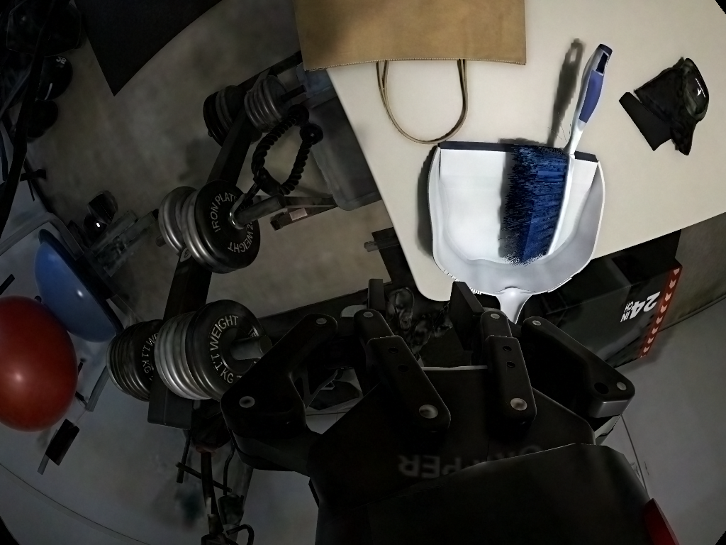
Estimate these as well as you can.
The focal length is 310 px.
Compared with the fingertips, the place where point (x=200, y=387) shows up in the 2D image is lower.
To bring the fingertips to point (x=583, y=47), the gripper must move 23.9 centimeters right, 24.2 centimeters up and 17.2 centimeters forward.
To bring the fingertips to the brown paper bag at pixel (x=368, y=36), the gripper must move 2.6 centimeters left, 21.0 centimeters up and 18.4 centimeters forward.
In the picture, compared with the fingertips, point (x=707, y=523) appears lower.
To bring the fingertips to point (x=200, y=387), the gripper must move 21.7 centimeters left, 16.1 centimeters down and 7.4 centimeters forward.
